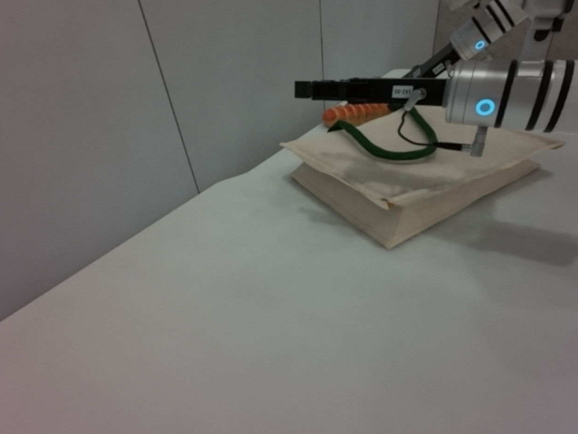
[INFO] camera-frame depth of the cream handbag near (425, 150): 0.451 m
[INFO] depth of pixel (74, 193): 0.391 m
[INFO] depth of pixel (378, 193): 0.377 m
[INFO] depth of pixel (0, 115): 0.318 m
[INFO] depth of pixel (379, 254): 0.385 m
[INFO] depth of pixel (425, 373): 0.268 m
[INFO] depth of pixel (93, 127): 0.388 m
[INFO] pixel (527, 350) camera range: 0.275 m
